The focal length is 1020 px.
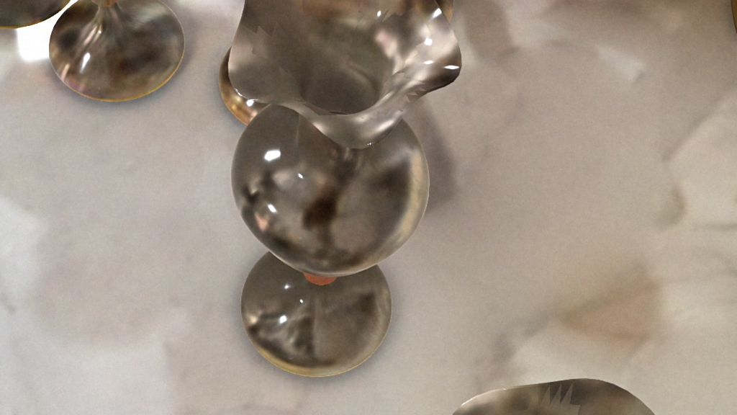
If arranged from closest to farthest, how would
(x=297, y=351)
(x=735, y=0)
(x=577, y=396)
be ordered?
(x=577, y=396) < (x=297, y=351) < (x=735, y=0)

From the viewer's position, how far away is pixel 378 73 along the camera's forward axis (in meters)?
0.387

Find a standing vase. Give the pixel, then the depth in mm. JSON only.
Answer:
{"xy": [343, 78], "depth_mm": 406}

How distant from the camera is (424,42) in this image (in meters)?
0.368

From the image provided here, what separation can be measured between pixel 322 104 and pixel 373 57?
0.043 metres

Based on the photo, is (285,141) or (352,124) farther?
(285,141)

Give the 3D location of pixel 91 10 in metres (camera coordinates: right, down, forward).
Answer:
(-0.170, -0.120, 0.625)

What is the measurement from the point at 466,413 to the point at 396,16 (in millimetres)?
151

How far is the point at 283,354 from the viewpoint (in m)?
0.547

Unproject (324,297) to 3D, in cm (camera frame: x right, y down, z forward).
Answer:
(-2.3, 4.8, 54.3)

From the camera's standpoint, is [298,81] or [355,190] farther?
[355,190]

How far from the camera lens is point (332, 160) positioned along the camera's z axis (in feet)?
1.324

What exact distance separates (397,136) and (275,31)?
0.090m

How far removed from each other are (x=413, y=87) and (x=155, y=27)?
1.044 feet

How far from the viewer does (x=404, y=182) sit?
428 mm

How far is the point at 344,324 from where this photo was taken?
547 millimetres

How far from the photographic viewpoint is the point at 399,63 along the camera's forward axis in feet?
1.228

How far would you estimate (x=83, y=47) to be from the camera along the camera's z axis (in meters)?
0.616
